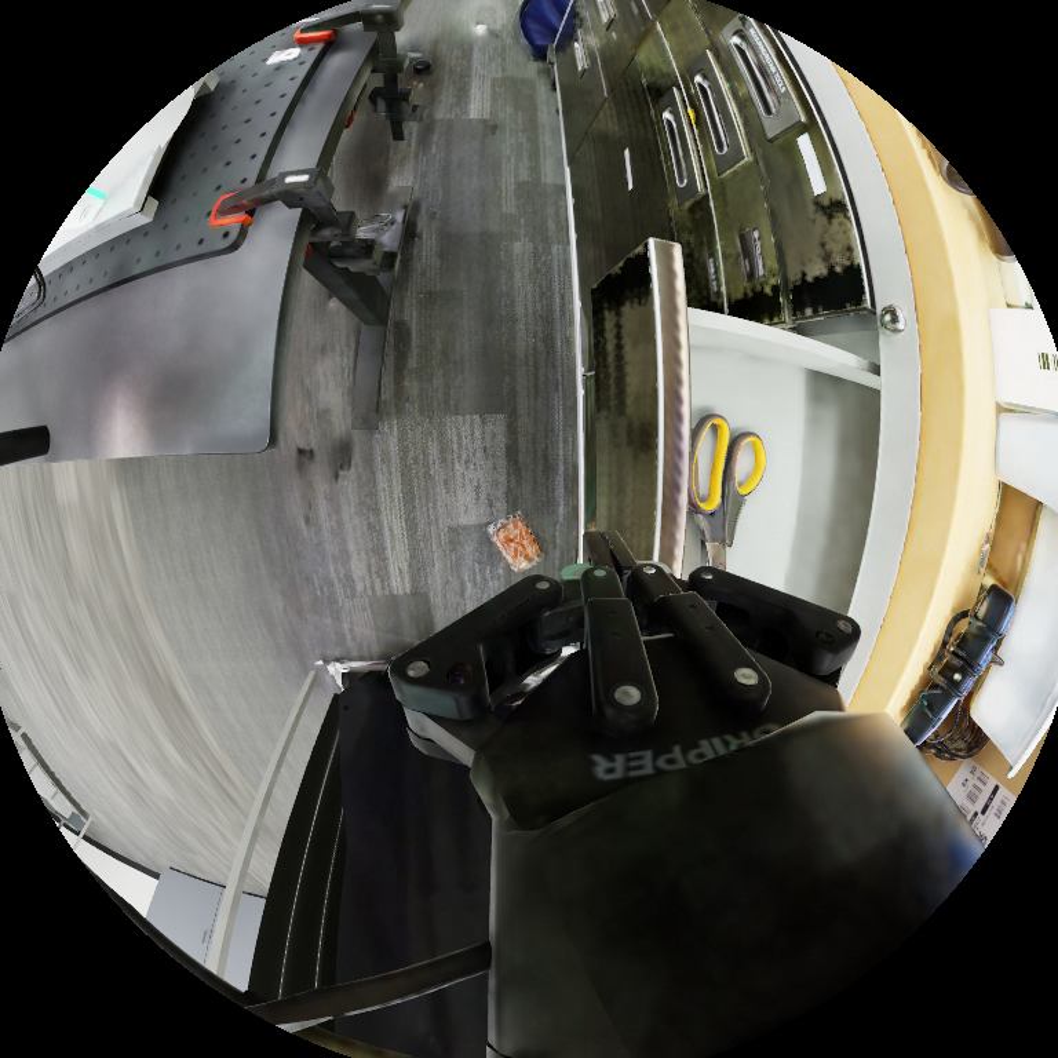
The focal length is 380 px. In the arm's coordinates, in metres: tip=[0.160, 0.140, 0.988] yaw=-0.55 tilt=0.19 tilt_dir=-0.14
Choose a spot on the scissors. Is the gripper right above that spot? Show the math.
Scissors: pixel (710, 514)
Where the gripper would land: (480, 439)
Offset right in the picture ≈ 0.116 m
Offset up in the picture ≈ -0.010 m
Picture right, in the arm's axes = (cos(yaw), sin(yaw)) = (cos(-0.55), sin(-0.55)) = (0.853, -0.523)
Picture up, in the arm's axes = (-sin(yaw), cos(yaw)) = (0.523, 0.853)
Move = offset right × picture right + offset up × picture up = 0.116 × (0.853, -0.523) + (-0.010) × (0.523, 0.853) = (0.094, -0.069) m
New position = tip + move = (0.160, 0.140) + (0.094, -0.069) = (0.254, 0.071) m
Length of the move = √(0.094² + (-0.069)²) = 0.117 m
Lined up (within 0.02 m)? 0.117 ≥ 0.02, so no
